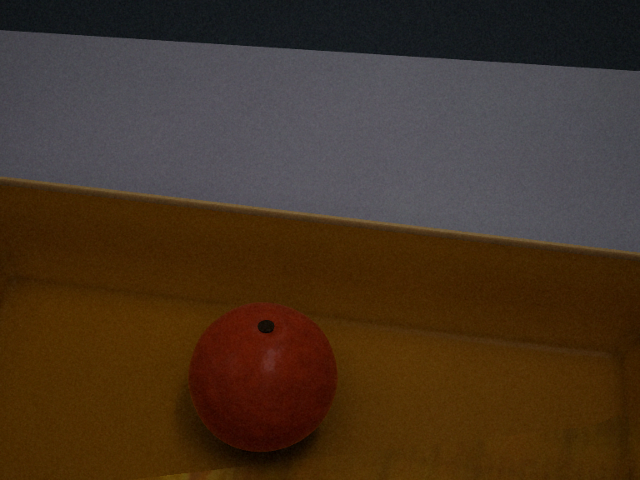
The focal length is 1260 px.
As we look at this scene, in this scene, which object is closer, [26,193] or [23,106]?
[26,193]

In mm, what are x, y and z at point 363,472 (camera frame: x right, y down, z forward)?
(22, 116, 628)

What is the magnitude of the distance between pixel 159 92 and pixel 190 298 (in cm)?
19.3

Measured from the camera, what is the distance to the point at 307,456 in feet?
2.080

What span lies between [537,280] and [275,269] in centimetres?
14.3

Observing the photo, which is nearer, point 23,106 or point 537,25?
point 23,106

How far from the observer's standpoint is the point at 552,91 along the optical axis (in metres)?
0.863

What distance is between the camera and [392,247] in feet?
2.245

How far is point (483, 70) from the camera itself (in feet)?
2.873

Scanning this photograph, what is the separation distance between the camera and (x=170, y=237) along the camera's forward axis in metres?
0.693

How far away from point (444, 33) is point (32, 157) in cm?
149.4

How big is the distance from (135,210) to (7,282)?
8.4 cm

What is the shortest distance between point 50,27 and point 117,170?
56.80 inches

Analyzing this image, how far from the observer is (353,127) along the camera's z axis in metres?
0.825

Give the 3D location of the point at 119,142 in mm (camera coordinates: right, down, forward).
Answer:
(-127, -62, 801)

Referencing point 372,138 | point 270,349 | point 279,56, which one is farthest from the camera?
point 279,56

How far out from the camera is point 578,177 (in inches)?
31.53

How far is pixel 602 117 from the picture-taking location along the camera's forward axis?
2.772ft

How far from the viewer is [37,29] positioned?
2143mm

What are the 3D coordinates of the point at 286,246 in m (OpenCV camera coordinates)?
(-0.018, 0.003, 0.689)

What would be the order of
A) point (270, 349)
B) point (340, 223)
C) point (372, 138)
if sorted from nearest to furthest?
point (270, 349), point (340, 223), point (372, 138)

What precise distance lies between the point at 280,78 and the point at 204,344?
0.980 feet

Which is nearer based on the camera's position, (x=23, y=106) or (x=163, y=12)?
(x=23, y=106)
